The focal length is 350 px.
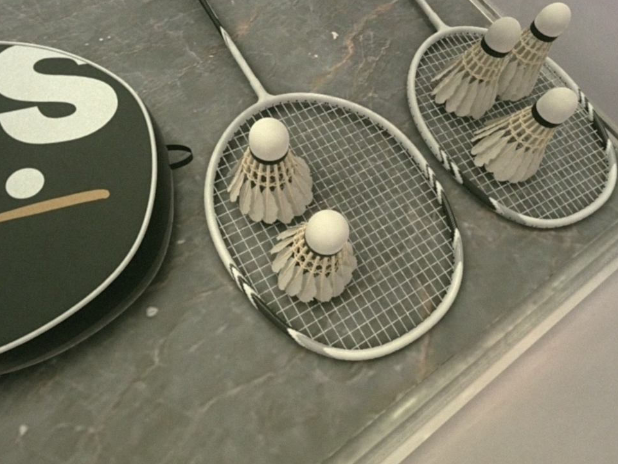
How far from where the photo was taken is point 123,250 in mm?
226

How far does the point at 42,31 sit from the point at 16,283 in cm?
26.4

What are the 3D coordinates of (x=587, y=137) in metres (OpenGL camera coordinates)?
(0.296, 0.101, -0.367)

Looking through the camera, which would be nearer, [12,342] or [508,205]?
[12,342]

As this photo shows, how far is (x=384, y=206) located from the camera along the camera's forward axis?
311 mm

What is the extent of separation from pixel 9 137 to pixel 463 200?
0.358 m

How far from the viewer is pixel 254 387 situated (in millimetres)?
249

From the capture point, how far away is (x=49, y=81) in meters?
0.264

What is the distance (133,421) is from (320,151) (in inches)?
9.89

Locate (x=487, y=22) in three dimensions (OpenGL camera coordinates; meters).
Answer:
(0.212, 0.249, -0.414)

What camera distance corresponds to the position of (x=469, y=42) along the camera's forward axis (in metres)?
0.398

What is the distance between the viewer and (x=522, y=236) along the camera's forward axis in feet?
1.034

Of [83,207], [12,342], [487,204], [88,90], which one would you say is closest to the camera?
[12,342]

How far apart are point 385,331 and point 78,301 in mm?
209

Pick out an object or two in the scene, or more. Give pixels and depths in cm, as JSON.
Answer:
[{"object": "white shuttlecock", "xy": [327, 242], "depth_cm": 20.3}, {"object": "badminton racket", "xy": [218, 243], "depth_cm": 27.0}]

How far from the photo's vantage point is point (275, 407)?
24.5cm

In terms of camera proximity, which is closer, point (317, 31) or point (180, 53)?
point (180, 53)

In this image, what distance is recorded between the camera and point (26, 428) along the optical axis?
0.227m
